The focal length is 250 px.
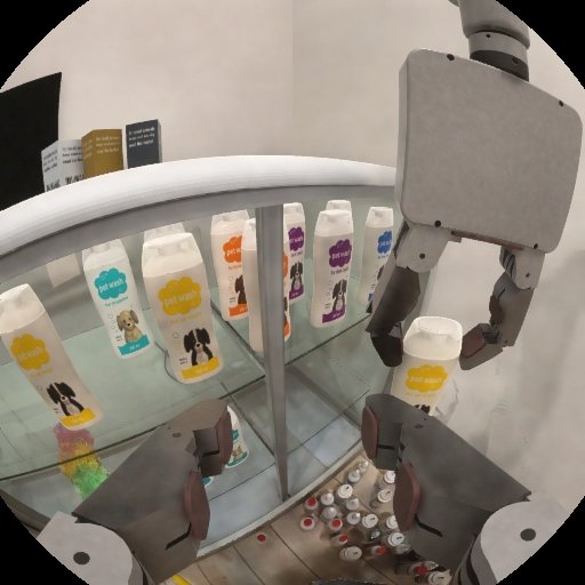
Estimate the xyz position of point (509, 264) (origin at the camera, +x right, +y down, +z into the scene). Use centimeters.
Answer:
(19.2, -2.5, 15.7)

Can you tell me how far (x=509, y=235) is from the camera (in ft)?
0.43

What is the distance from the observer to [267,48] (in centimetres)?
53.7

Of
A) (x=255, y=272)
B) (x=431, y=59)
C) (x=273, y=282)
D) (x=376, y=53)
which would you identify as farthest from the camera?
(x=376, y=53)

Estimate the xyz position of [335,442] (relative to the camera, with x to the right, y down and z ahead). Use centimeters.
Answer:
(17.0, 59.5, 83.7)

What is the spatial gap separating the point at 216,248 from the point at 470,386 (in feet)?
2.32

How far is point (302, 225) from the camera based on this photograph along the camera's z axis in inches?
17.32

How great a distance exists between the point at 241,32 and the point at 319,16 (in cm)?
26.8

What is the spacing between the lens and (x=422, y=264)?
0.17m

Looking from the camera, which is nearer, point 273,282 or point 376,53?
point 273,282

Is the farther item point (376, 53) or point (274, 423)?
point (376, 53)

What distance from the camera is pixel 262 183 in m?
0.16

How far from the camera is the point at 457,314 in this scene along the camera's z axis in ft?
1.69

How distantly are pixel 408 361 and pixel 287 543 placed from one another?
0.88 meters

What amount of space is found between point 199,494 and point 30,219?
15.7 centimetres

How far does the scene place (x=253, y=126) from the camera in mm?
657

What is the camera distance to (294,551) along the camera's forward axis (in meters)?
0.51

